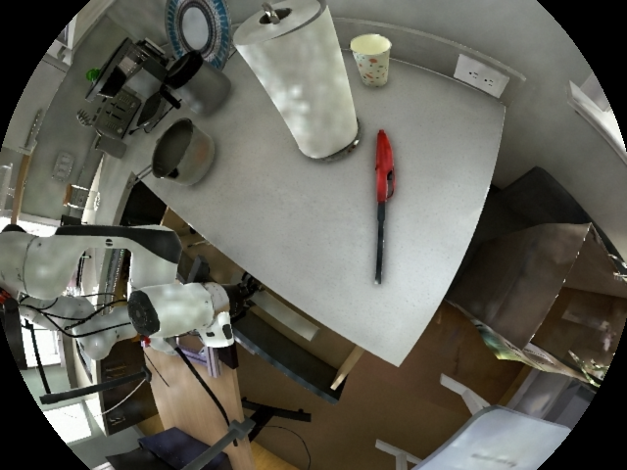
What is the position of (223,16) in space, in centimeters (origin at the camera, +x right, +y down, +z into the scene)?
(-25.6, -62.5, 38.0)

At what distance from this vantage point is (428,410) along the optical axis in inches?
39.60

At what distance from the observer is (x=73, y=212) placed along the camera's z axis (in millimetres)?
838

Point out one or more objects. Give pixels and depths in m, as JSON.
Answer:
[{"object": "kitchen paper roll", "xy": [297, 52], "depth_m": 0.187}, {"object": "metal pot", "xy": [190, 147], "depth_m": 0.440}, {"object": "jug", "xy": [201, 88], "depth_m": 0.476}, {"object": "paper bag", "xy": [519, 295], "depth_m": 0.303}]

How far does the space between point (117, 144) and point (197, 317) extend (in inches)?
39.24

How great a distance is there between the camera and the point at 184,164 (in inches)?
17.72

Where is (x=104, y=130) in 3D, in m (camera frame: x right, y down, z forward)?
(-1.044, -0.521, 0.675)

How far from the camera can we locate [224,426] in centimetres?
60.7

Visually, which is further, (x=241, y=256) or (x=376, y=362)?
(x=376, y=362)

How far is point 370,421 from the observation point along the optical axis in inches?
43.49

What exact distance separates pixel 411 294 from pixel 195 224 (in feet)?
1.714

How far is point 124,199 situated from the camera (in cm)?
72.2

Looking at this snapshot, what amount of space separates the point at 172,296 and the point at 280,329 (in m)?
0.384

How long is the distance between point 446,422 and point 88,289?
2.384m

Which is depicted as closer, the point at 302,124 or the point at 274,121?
the point at 302,124

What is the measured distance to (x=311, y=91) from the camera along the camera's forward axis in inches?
9.91

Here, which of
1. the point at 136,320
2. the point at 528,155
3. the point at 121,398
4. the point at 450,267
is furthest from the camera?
the point at 121,398

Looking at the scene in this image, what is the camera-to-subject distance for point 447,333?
1.069 metres
